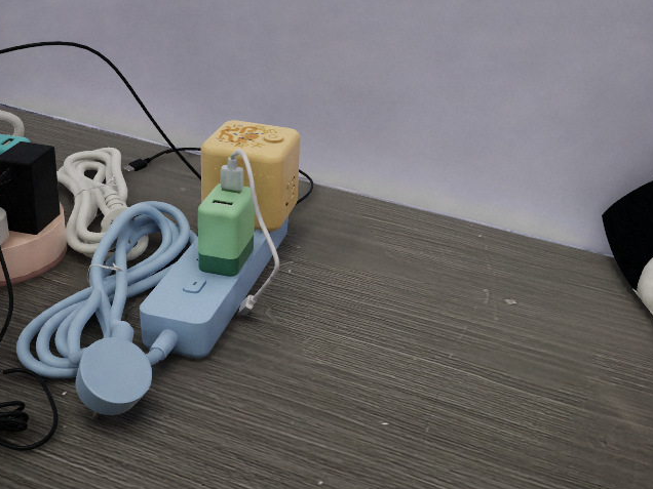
camera to the green plug at (227,204) distance pls

Around 51.9 cm

Is point (185,100) or is the light blue power strip at (174,304) the farther one from the camera?

Point (185,100)

Can you tell how far the black power adapter at (31,198) is from the camera?

Around 54.6 cm

Depth estimate for point (209,422), please.

Around 45.2 cm

What's the camera's distance to point (145,248)?

Around 59.5 cm

